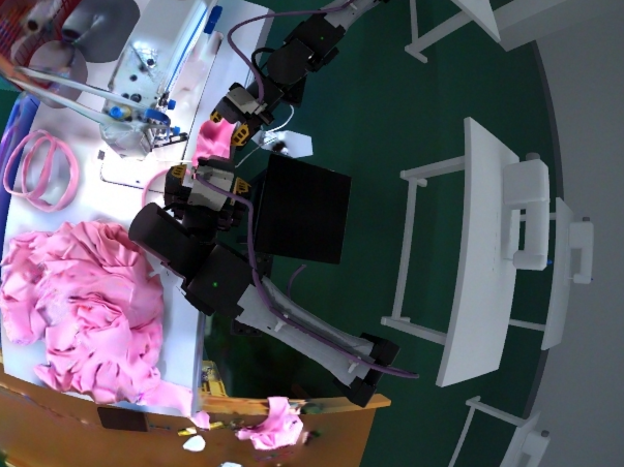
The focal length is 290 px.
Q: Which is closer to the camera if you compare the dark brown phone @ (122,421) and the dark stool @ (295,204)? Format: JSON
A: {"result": "dark brown phone"}
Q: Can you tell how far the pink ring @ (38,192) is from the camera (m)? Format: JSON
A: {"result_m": 0.436}
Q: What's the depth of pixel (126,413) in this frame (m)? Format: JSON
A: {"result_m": 0.609}
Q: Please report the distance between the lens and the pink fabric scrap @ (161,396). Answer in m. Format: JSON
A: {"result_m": 0.585}
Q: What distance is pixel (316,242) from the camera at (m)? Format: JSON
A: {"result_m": 1.116}
